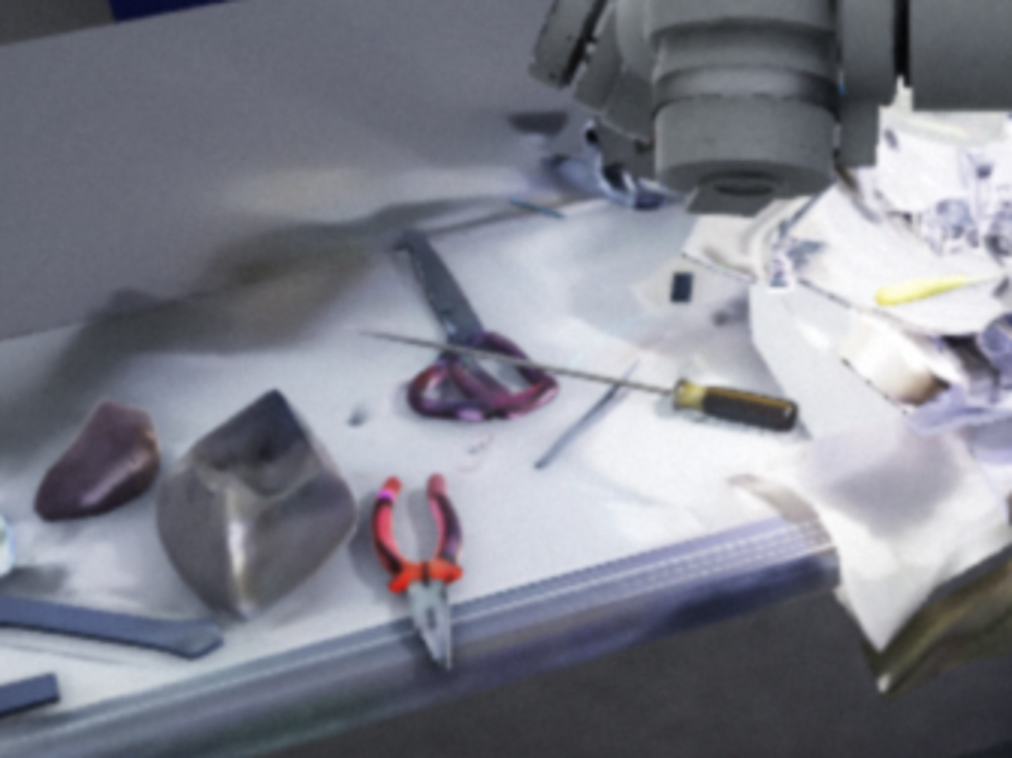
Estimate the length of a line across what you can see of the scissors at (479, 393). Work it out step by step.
Physical span ≈ 10.7 cm
Endpoints: (414, 380), (543, 406)
Span in the image = √((543 − 414)² + (406 − 380)²) = 132 px
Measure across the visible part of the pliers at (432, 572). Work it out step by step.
Physical span ≈ 5.2 cm
Endpoints: (387, 572), (461, 572)
Span in the image = 461 − 387 = 74 px
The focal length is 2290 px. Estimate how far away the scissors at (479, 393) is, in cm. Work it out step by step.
Distance from the camera = focal length × physical span ÷ span in the image = 2290 × 10.7 ÷ 132 = 185.6 cm
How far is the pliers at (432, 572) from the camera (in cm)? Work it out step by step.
Distance from the camera = focal length × physical span ÷ span in the image = 2290 × 5.2 ÷ 74 = 160.9 cm
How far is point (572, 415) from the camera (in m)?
1.756
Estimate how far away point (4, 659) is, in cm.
156.4
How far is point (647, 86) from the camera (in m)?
1.338
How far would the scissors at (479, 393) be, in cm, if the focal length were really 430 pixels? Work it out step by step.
Distance from the camera = focal length × physical span ÷ span in the image = 430 × 10.7 ÷ 132 = 34.9 cm
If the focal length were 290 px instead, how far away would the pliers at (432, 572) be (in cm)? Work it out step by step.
Distance from the camera = focal length × physical span ÷ span in the image = 290 × 5.2 ÷ 74 = 20.4 cm
